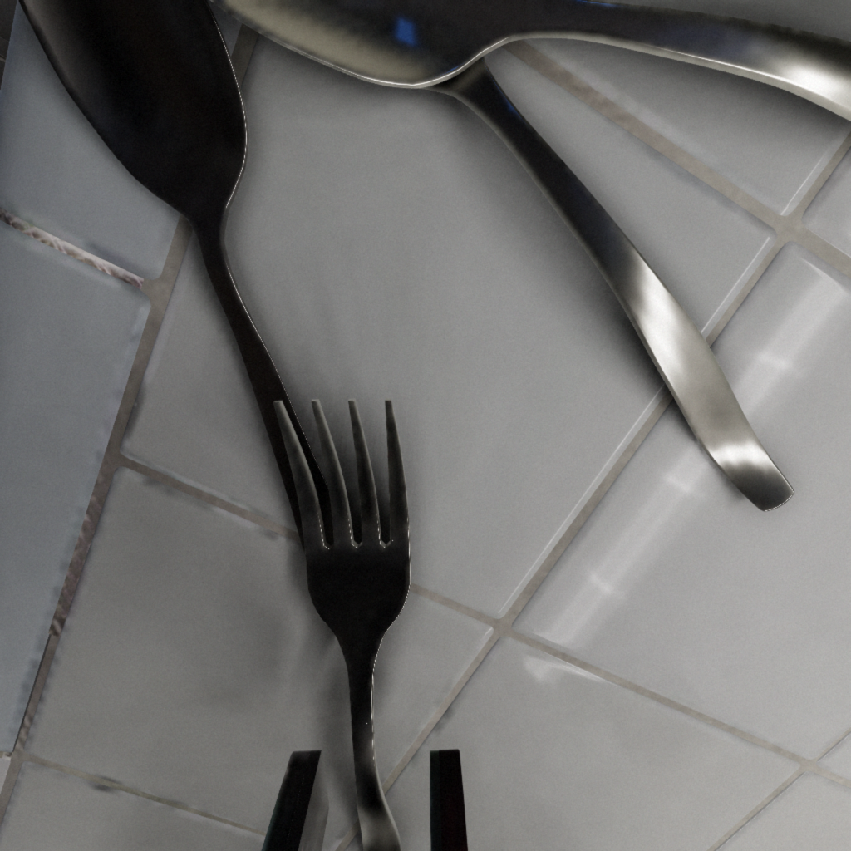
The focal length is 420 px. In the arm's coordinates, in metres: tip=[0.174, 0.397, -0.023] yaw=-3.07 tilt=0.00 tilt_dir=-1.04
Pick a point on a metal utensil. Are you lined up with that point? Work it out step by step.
Metal utensil: at (704, 416)
Going straight down, the gripper lands at: (386, 693)
Gap right in the image ≈ 0.071 m
Gap up in the image ≈ 0.084 m
Image right, in the arm's axes = (cos(yaw), sin(yaw)) = (cos(-3.07), sin(-3.07)) = (-0.997, -0.072)
Image up, in the arm's axes = (-sin(yaw), cos(yaw)) = (0.072, -0.997)
Move = gap right · image right + gap up · image up = 0.071 · (-0.997, -0.072) + 0.084 · (0.072, -0.997) = (-0.065, -0.089) m
Goal = tip + move = (0.174, 0.397) + (-0.065, -0.089) = (0.109, 0.308) m
Distance to move = √((-0.065)² + (-0.089)²) = 0.110 m
Lined up (within 0.02 m)? 0.110 ≥ 0.02, so no
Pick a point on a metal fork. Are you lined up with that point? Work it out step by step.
Metal fork: at (340, 592)
Going straight down, the gripper lands at: (386, 693)
Gap right in the image ≈ -0.009 m
Gap up in the image ≈ 0.041 m
Image right, in the arm's axes = (cos(yaw), sin(yaw)) = (cos(-3.07), sin(-3.07)) = (-0.997, -0.072)
Image up, in the arm's axes = (-sin(yaw), cos(yaw)) = (0.072, -0.997)
Move = gap right · image right + gap up · image up = -0.009 · (-0.997, -0.072) + 0.041 · (0.072, -0.997) = (0.012, -0.040) m
Goal = tip + move = (0.174, 0.397) + (0.012, -0.040) = (0.186, 0.357) m
Distance to move = √(0.012² + (-0.040)²) = 0.042 m
Lined up (within 0.02 m)? 0.042 ≥ 0.02, so no
